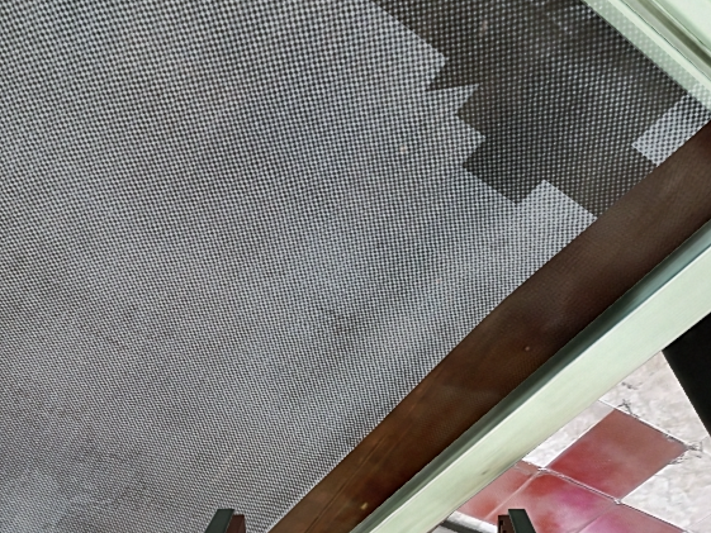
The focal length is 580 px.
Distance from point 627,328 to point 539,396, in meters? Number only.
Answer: 0.079
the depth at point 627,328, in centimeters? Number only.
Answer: 36.9
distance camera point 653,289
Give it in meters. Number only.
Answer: 0.356
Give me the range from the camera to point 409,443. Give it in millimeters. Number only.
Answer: 470
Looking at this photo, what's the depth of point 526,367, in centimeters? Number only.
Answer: 41.9
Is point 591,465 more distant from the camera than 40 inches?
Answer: yes
